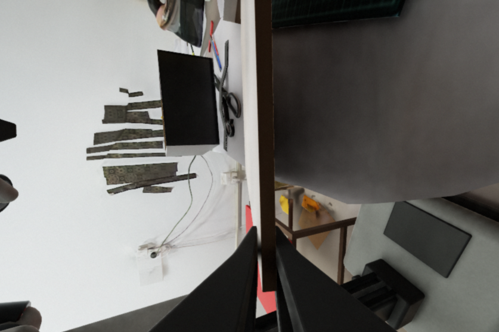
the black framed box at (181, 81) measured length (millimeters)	358
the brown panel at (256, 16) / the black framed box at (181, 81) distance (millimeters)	607
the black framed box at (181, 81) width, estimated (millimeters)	155
